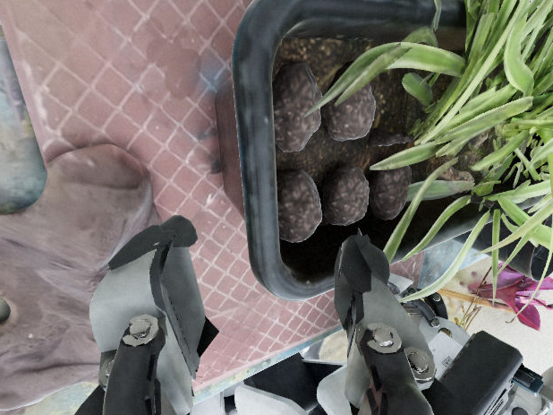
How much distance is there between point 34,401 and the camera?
0.847 feet

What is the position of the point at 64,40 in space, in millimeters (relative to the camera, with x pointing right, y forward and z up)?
(-153, 216, 119)

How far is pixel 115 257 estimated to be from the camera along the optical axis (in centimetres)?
8.4

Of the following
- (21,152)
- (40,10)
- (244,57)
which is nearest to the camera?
(244,57)

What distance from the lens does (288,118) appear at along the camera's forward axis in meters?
0.199

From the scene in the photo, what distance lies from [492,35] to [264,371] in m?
0.874

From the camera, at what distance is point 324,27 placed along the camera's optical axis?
0.605 feet

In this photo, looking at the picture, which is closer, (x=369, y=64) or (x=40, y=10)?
(x=369, y=64)

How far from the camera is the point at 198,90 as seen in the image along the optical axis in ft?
0.901

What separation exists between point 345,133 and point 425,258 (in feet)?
1.478

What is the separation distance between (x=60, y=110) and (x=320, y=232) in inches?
9.02

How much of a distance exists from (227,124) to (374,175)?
13.2cm

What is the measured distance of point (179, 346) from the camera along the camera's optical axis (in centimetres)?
9.1

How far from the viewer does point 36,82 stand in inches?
8.37

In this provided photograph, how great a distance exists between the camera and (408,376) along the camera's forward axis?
6.8 centimetres

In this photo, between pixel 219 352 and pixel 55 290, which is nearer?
pixel 55 290

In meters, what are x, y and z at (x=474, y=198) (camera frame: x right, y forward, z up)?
(0.186, 0.304, 0.007)

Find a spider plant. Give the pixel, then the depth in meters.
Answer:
[436, 186], 0.277 meters
